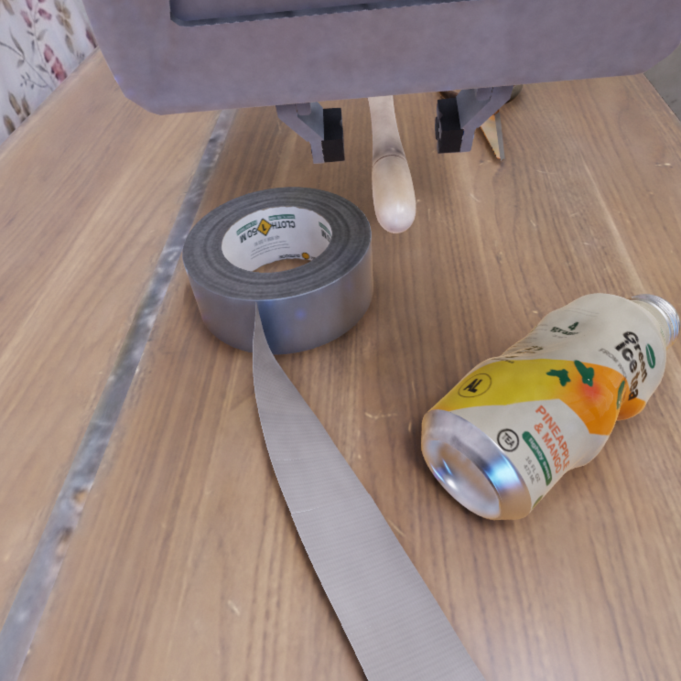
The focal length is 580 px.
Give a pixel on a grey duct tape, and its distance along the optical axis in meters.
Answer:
(240, 303), 0.365 meters

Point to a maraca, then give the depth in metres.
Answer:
(391, 188), 0.238 metres

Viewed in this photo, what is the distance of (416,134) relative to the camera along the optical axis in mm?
606

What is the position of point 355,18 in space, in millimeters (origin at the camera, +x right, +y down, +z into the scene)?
(5, -104, 187)

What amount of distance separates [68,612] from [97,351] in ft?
0.602

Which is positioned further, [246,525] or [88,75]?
[88,75]

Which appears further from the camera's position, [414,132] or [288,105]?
[414,132]

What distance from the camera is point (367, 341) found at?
1.307 ft

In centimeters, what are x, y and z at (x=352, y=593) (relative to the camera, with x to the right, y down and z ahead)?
(0.6, 11.6, 26.8)

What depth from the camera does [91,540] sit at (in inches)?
12.21

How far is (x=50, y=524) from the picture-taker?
12.53 inches

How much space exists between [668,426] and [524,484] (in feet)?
0.425

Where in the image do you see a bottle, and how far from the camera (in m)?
(557, 406), 0.268 m

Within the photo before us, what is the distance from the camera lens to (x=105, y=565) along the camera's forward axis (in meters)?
0.300

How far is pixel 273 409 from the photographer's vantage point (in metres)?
0.333

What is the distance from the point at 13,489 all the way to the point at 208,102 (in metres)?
0.255

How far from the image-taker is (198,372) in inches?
15.38

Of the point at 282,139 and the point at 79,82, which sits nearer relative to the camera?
the point at 282,139

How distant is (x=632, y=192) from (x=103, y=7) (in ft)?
1.506

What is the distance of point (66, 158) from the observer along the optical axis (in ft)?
2.068
